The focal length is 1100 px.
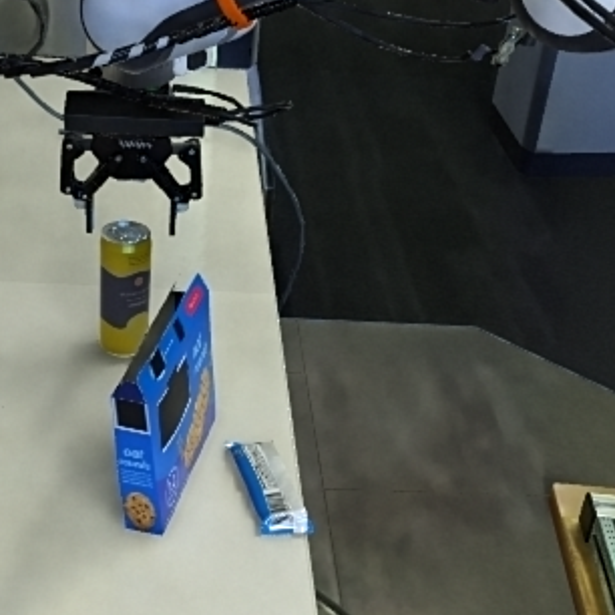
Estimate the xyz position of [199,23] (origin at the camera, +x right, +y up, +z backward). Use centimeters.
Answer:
(-8.7, 22.7, -88.8)

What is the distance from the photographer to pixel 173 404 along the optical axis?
0.983m

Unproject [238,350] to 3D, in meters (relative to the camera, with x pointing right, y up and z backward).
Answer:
(-0.081, -0.051, -1.278)

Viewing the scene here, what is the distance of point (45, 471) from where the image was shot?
1.052m

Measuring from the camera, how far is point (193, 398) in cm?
105.1

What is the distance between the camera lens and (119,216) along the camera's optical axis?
1.553 m

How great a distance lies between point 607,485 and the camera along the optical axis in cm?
255.7

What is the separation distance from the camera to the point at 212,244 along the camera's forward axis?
150.6cm

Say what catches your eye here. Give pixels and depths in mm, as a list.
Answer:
- blue snack box (157, 465): 960 mm
- yellow can (115, 308): 1204 mm

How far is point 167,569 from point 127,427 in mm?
133

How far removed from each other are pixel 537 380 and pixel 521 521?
0.592m

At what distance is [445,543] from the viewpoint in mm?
2319

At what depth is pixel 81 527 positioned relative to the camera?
3.246 feet
